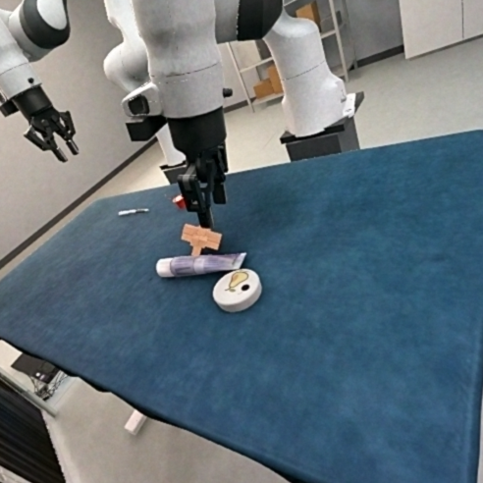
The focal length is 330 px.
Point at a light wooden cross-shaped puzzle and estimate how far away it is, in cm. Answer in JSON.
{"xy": [193, 237], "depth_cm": 57.7}
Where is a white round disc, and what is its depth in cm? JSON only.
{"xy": [236, 287], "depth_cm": 47.4}
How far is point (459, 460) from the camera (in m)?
0.24
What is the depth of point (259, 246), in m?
0.56
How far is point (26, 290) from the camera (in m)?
0.87
